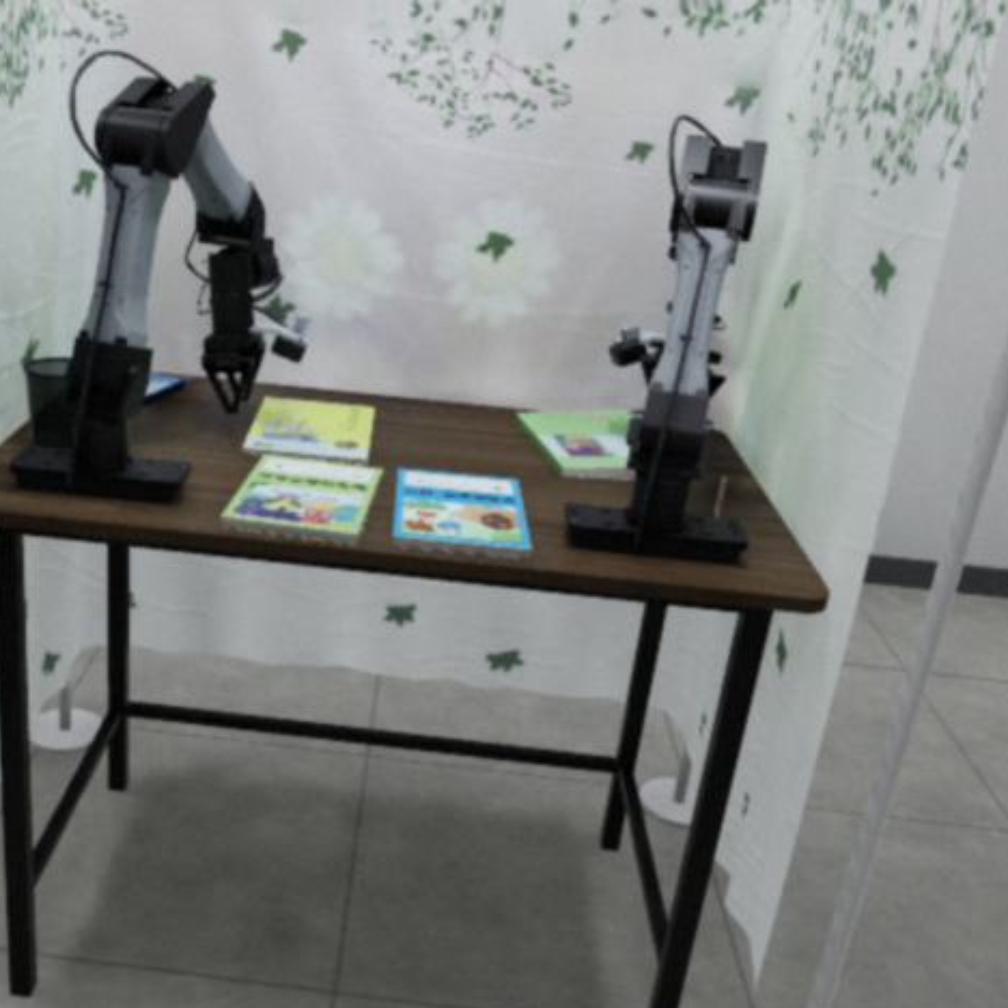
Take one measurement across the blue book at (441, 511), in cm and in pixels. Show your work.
Actual size ≈ 15.2 cm
Opposite edges: (394, 507), (525, 519)
Size in pixels = √((525 - 394)² + (519 - 507)²) = 132 px
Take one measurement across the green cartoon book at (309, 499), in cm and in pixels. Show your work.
Actual size ≈ 15.5 cm
Opposite edges: (239, 490), (369, 507)
Size in pixels = √((369 - 239)² + (507 - 490)²) = 131 px
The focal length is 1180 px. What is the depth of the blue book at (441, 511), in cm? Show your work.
Depth = focal length · actual size / size in pixels = 1180 · 15.2 / 132 = 135.9 cm
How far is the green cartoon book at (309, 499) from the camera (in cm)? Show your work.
Depth = focal length · actual size / size in pixels = 1180 · 15.5 / 131 = 139.6 cm
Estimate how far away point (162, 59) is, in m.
1.653
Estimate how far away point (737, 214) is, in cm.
130.7
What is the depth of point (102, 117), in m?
1.297
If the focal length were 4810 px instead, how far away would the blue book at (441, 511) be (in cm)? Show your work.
Depth = focal length · actual size / size in pixels = 4810 · 15.2 / 132 = 553.9 cm
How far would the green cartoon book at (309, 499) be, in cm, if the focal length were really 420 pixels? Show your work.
Depth = focal length · actual size / size in pixels = 420 · 15.5 / 131 = 49.7 cm
